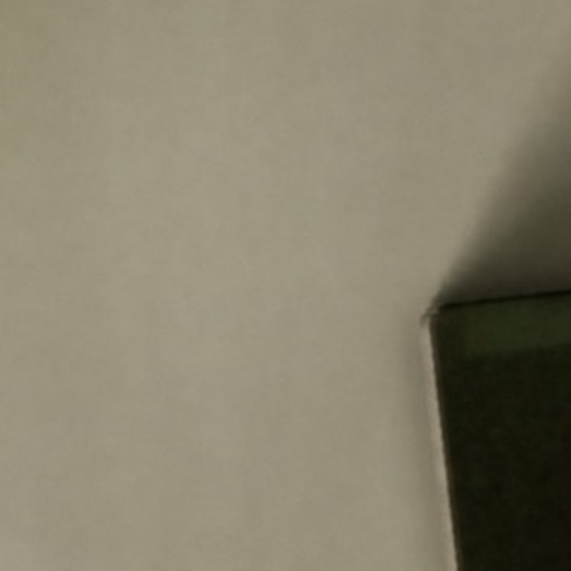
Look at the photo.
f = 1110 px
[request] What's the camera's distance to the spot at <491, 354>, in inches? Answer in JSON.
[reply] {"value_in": 7.2}
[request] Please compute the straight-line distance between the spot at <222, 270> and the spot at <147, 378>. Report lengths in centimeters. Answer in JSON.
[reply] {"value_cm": 2.6}
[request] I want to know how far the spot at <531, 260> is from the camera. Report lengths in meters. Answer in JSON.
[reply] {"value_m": 0.215}
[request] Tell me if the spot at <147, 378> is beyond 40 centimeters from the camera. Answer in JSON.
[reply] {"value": false}
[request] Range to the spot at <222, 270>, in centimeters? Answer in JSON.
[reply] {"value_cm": 21.8}
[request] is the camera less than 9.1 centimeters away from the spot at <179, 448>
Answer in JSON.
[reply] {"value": false}
